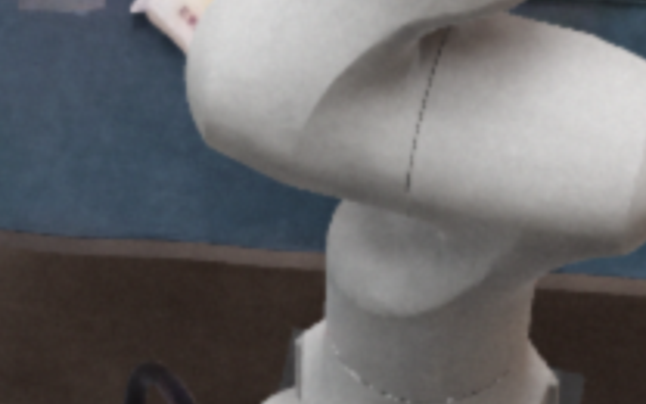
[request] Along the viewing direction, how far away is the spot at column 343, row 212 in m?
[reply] 2.08 m
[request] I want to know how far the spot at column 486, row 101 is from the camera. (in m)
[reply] 1.92 m
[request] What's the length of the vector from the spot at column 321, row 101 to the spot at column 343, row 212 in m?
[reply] 0.16 m
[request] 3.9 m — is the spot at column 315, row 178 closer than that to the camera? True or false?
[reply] true
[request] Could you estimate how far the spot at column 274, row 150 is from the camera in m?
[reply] 1.95 m
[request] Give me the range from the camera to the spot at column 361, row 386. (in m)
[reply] 2.12 m
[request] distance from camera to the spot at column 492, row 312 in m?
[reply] 2.04 m
